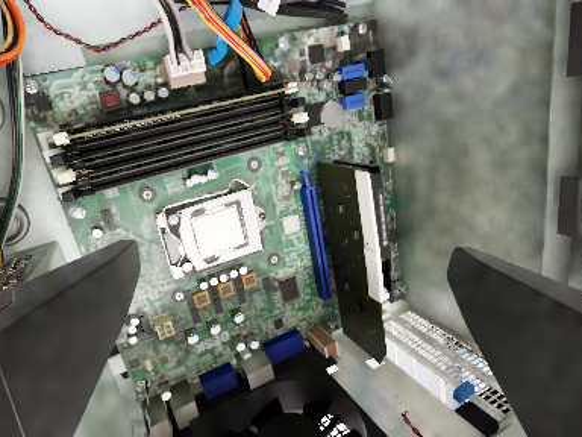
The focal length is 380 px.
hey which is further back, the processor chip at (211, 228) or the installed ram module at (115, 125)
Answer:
The processor chip.
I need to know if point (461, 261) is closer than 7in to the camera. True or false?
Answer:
True.
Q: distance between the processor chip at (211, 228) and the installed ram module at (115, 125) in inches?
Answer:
3in.
